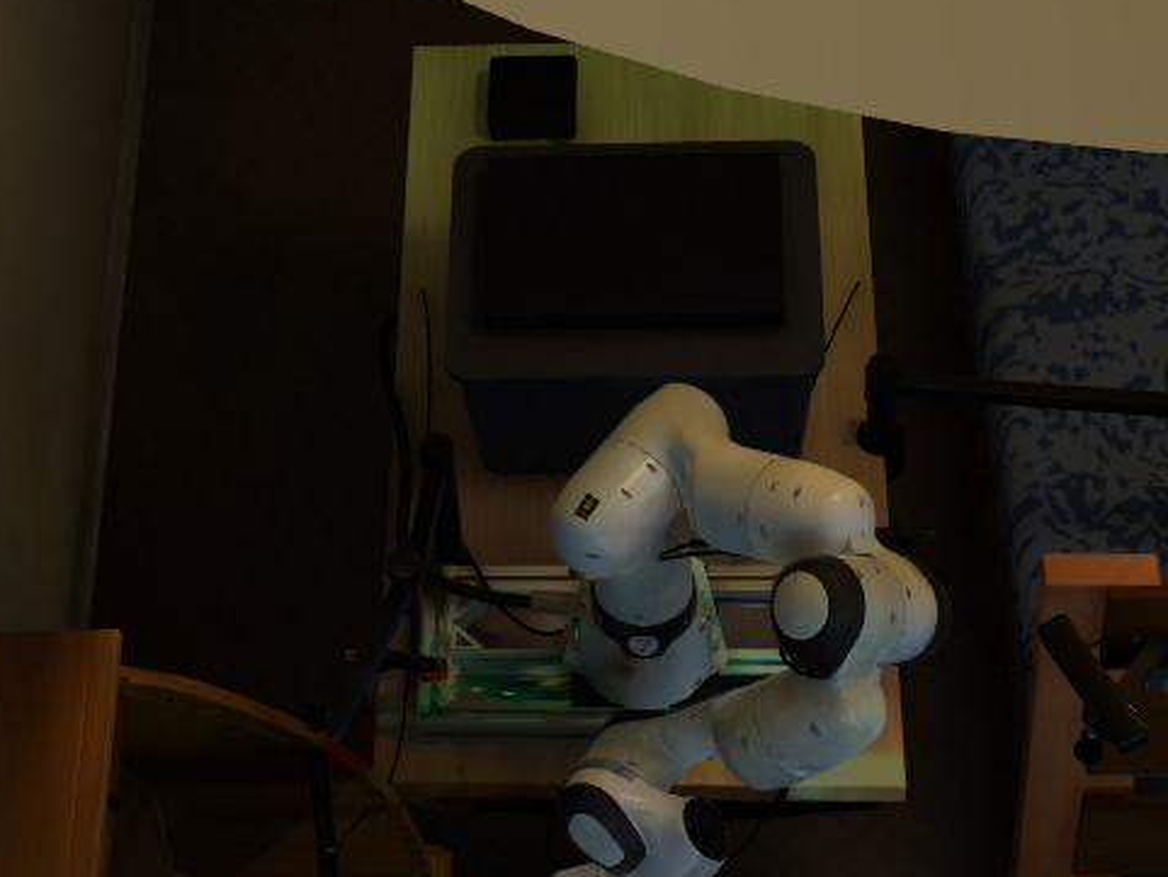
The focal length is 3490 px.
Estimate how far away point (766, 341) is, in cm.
412.5
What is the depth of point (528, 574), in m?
4.149
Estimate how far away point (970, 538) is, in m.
5.115
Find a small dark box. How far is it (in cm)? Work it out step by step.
Location: (516, 88)
Opposite edges: (488, 98), (577, 98)
Size in the image = 577 - 488 = 89 px
True size ≈ 12.0 cm
Distance = focal length · true size / size in the image = 3490 · 12.0 / 89 = 470.6 cm
